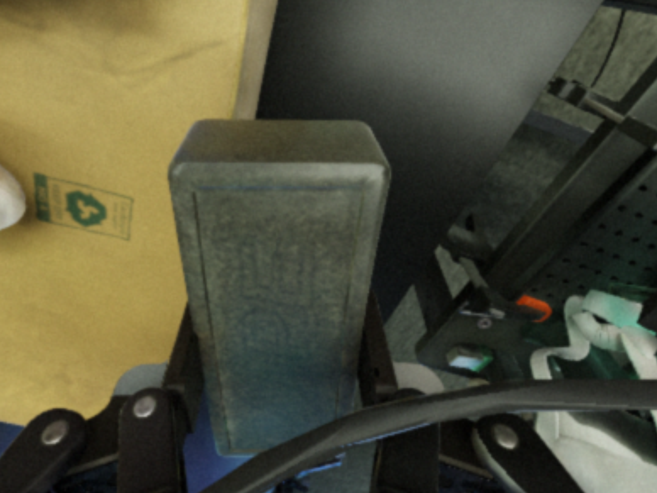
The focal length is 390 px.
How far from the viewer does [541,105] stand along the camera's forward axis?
3.935 ft

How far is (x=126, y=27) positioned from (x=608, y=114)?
424mm

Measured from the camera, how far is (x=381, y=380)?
0.350 ft

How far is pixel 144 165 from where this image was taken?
17.9 centimetres

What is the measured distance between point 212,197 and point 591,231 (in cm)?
49.2

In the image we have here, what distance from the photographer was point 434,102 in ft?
1.433

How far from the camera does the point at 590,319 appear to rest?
515 millimetres

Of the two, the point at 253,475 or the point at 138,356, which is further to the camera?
the point at 138,356

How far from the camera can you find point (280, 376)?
127 mm

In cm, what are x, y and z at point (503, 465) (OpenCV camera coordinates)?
(3.5, 4.4, 9.1)

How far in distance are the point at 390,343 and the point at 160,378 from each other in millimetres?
1770

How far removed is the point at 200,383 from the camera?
119 millimetres

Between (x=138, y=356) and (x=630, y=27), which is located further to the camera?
(x=630, y=27)

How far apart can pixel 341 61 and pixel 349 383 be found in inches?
14.29

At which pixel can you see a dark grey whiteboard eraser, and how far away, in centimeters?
(254, 197), 8.6 centimeters

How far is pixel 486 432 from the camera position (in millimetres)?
95

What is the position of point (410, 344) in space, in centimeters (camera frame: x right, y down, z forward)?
(34.1, 41.3, 182.1)

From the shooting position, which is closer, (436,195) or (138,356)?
(138,356)
